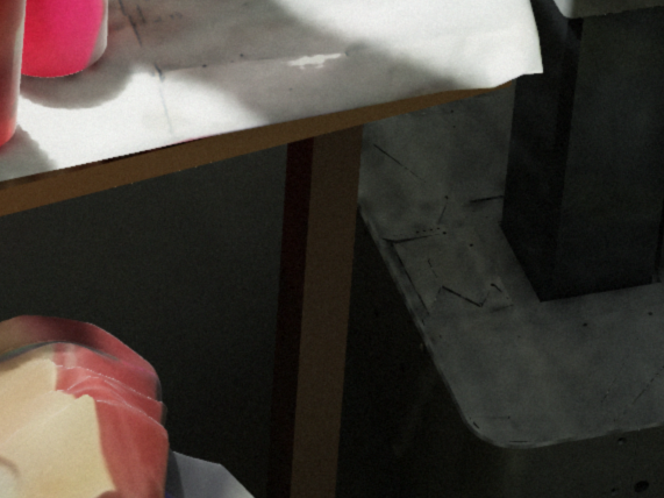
Operator: Let me check the distance from point (x=69, y=482) to the red beige cushion at (x=14, y=412).
(1) 8 cm (2) 12 cm (3) 5 cm (4) 3 cm
Robot: 2
Operator: Can you measure point (x=419, y=349) to point (x=308, y=343)?
(1) 150 cm (2) 33 cm (3) 318 cm (4) 70 cm
Robot: 2
Operator: What's the camera's distance to point (x=405, y=244)?
(1) 84 cm (2) 224 cm (3) 365 cm (4) 137 cm
Robot: 3
